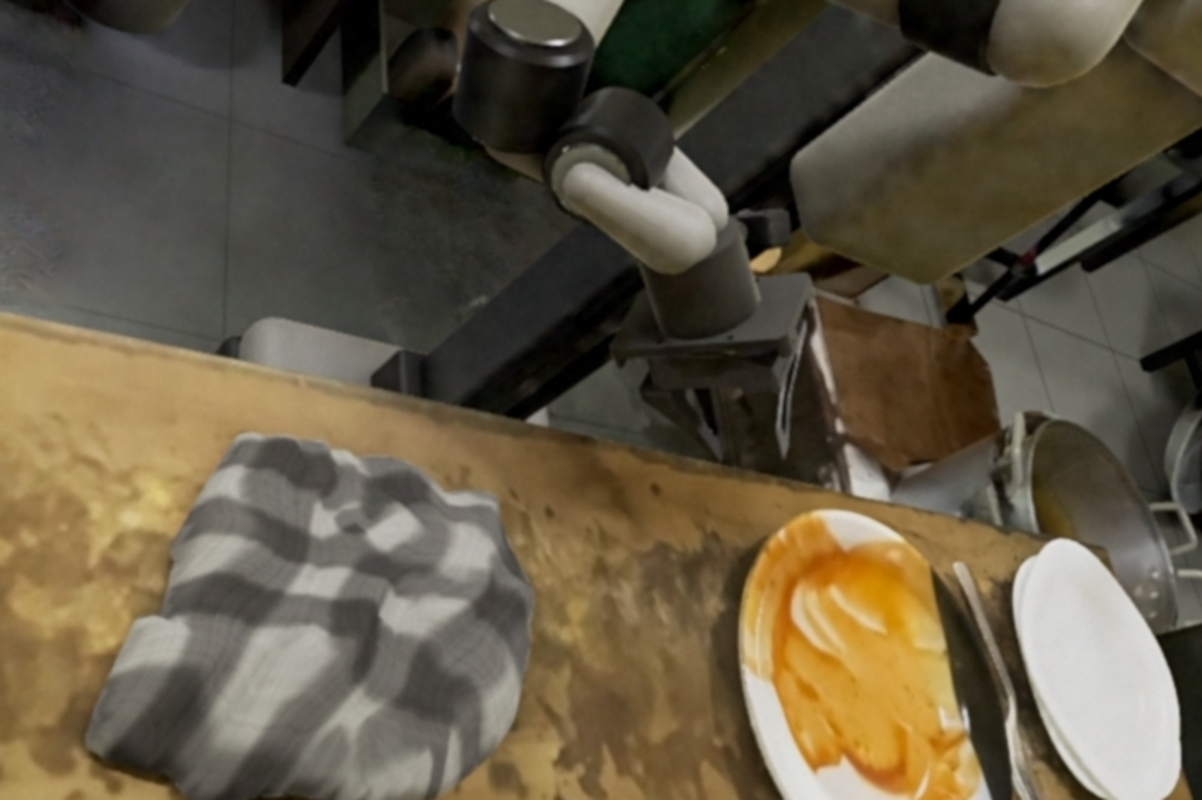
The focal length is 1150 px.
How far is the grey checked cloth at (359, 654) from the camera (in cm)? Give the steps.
Real size ≈ 17.0 cm
Endpoints: (169, 584), (515, 713)
Apparent size = √((515 − 169)² + (713 − 584)²) = 369 px
Depth = focal length × real size ÷ apparent size = 1150 × 17.0 ÷ 369 = 53.0 cm
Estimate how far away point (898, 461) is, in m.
2.139
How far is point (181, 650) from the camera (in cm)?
49.6
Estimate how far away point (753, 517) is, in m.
0.806
